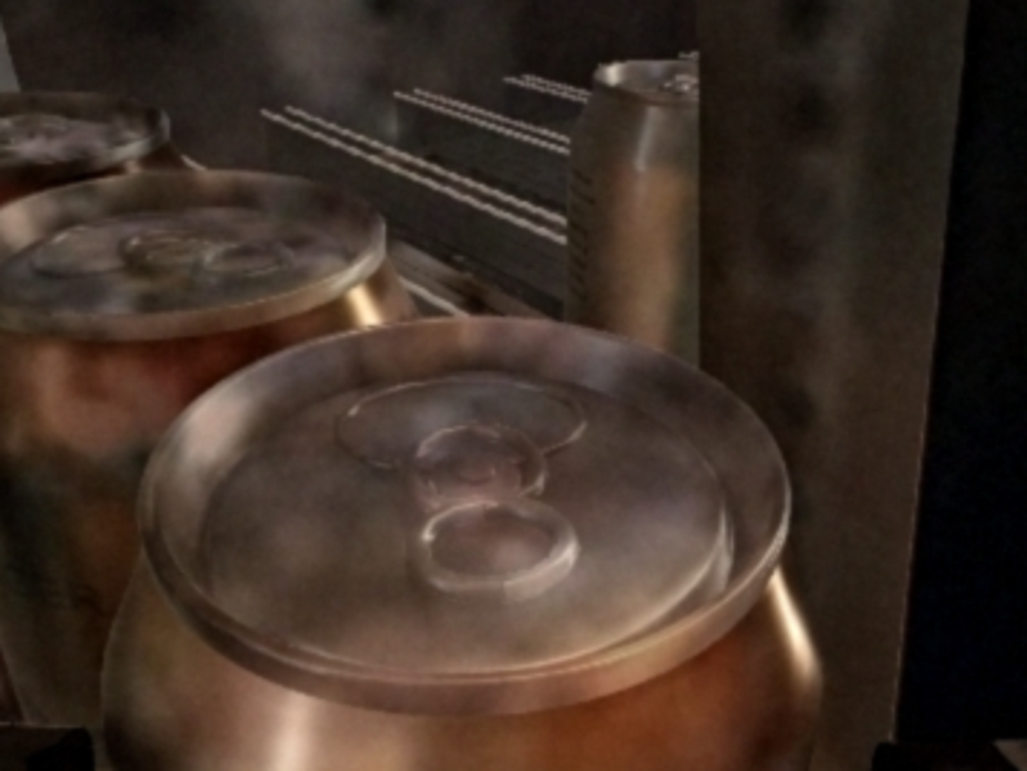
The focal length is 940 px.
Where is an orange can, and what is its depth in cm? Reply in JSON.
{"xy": [306, 726], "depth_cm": 6.1}
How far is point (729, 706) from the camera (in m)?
0.07
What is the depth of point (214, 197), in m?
0.14
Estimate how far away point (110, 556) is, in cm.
10.8
